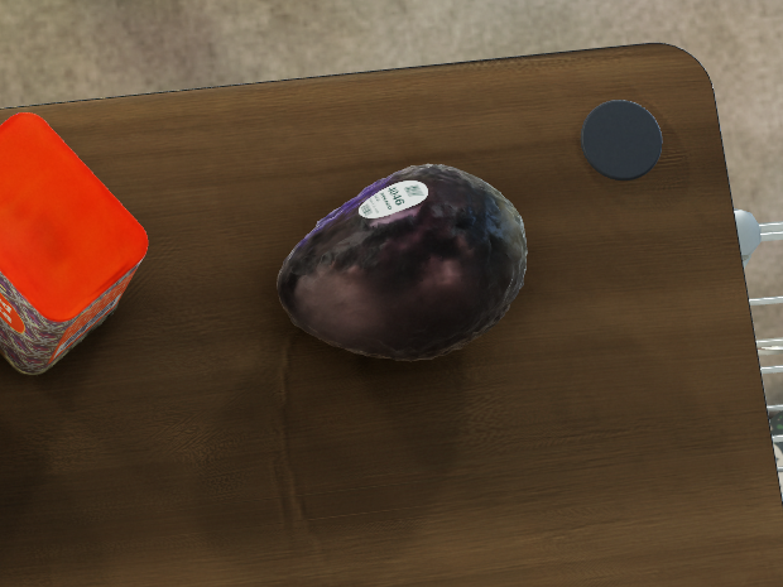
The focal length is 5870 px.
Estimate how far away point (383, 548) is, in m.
1.973
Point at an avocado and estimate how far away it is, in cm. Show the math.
Pixel: (407, 231)
Edges: (317, 336), (510, 201)
Span in pixels = √((510 - 317)² + (336 - 201)²) = 236 px
Real span ≈ 7.8 cm
Depth = focal length · real span / span in pixels = 5870 · 7.8 / 236 = 194.0 cm
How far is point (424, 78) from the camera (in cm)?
202.0
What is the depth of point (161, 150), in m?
1.994
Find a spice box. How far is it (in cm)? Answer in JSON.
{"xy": [22, 338], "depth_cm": 193.1}
